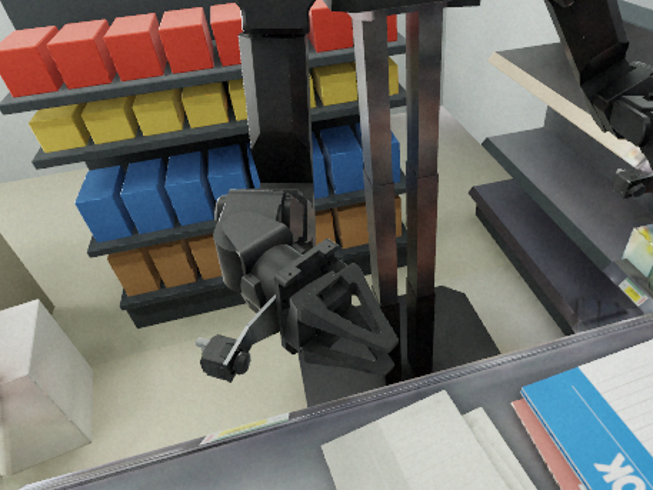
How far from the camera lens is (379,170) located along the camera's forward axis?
88.0 centimetres

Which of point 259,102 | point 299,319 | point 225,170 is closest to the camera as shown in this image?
point 299,319

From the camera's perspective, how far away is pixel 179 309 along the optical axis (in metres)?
1.98

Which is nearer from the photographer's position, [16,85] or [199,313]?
[16,85]

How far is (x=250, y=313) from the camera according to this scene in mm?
1986

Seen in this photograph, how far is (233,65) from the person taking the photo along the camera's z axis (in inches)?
56.17

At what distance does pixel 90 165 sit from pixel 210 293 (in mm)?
670

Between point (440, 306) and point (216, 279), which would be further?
point (216, 279)

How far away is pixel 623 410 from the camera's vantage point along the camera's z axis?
0.43m

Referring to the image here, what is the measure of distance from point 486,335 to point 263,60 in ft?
3.77

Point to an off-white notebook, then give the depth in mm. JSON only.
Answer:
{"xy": [505, 469], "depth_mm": 410}

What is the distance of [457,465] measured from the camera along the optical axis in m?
0.41

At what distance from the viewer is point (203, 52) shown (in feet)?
4.56

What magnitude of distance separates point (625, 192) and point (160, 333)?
5.988ft

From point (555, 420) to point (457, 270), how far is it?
1624 mm

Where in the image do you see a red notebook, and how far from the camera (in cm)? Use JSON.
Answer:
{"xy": [543, 439], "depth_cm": 43.2}

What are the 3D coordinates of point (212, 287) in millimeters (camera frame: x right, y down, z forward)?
(-454, 172, 1900)

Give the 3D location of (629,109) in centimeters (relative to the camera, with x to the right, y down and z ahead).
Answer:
(46.5, -20.9, 66.3)

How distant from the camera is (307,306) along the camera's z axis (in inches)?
14.37
